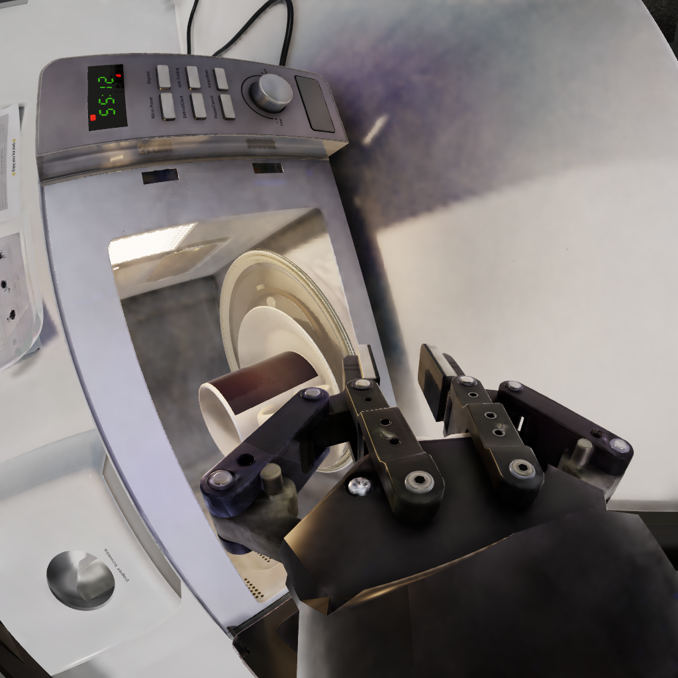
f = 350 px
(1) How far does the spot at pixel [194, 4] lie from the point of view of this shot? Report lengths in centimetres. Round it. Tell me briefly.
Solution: Looks like 37 cm.
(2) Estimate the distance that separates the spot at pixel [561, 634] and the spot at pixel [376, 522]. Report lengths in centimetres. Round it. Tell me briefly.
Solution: About 5 cm, straight-line.
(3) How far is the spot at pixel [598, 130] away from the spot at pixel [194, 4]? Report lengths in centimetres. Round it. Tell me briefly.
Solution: roughly 68 cm
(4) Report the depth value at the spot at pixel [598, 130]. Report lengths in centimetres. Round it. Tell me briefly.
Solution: Approximately 14 cm.
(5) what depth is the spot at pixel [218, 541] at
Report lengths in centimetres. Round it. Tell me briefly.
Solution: Around 20 cm.
